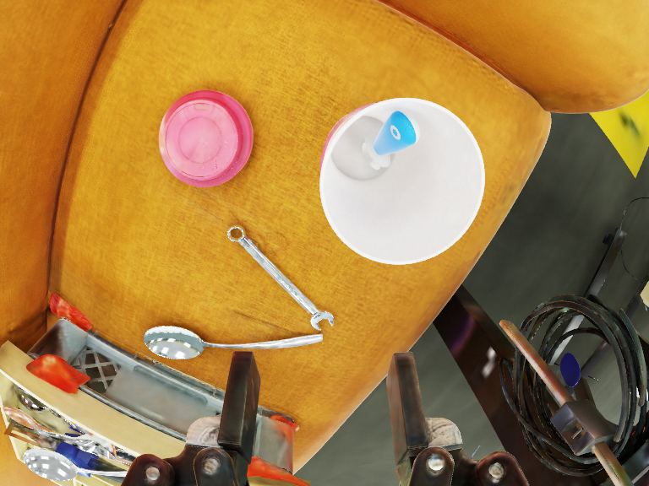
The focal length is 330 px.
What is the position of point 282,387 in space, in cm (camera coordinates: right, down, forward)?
(-5.9, 20.6, 44.0)

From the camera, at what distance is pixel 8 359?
0.839 feet

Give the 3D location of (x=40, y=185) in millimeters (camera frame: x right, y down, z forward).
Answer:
(-325, -66, 279)

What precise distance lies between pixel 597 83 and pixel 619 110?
93.2 cm

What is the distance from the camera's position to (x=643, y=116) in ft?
2.49

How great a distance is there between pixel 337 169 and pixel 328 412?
38.0 centimetres

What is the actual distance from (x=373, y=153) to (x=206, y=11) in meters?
0.22

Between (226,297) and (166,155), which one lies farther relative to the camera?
(226,297)

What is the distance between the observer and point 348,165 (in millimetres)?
322

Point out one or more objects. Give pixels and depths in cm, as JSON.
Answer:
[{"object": "coiled cable", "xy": [531, 437], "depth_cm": 24.5}, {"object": "copper-coloured spoon", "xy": [31, 423], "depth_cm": 28.5}, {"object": "metal utensil", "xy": [43, 463], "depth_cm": 26.3}, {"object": "wrench", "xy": [286, 285], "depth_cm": 37.2}]

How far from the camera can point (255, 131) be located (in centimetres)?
31.0

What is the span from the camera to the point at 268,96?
0.30m

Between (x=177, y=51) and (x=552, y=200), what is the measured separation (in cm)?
103.2

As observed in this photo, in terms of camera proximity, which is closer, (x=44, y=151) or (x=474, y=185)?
(x=474, y=185)

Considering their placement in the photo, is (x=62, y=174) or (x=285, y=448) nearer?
(x=62, y=174)

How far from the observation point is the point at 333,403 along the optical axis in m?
0.48

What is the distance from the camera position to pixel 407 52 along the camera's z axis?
0.936ft

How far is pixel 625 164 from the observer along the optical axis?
2.723 ft
